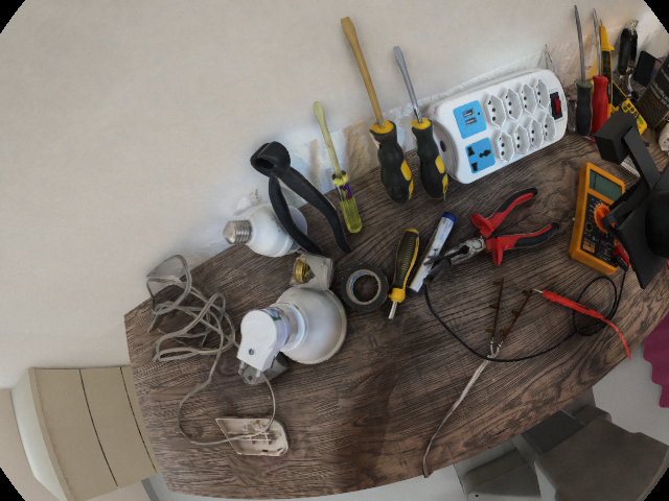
- how far away is the red pliers at pixel (517,196) from the camera in this shot
Don't use digits.
- Ten inches.
- Estimate, in the real 3D scene, the distance from point (317,113) to the white power strip at pixel (460,129). Don't use digits.
- Six inches.
- How far does point (214,466) lie from the point of view of this shot? Don't use digits.
- Twelve inches.
- How far is the black yellow screwdriver at pixel (435,187) from me, looking through this camera? Don't use digits.
- Eleven inches.
- what is distance of the white power strip at pixel (460,129) to the camera
Don't use digits.
- Nine inches.
- Of the tangled grey cable at pixel (194,350) and point (529,205), which has the smaller depth?
- Point (529,205).
- How far does point (317,113) lie from the point of view of this shot? Don't use digits.
- Eight inches.
- Say the depth of point (429,176). Don't use digits.
- Ten inches.
